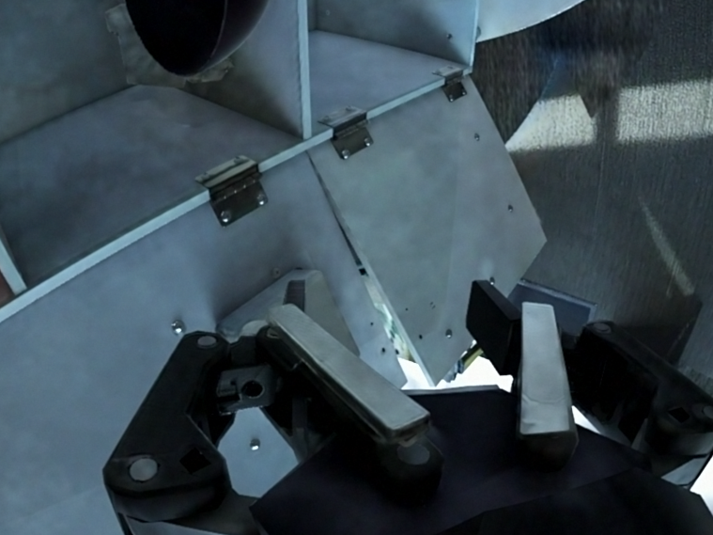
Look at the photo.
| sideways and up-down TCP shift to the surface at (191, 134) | left 0.134 meters, then up 0.041 meters |
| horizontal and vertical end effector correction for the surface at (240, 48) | left 0.088 meters, then up 0.114 meters |
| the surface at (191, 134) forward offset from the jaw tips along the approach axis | 0.225 meters |
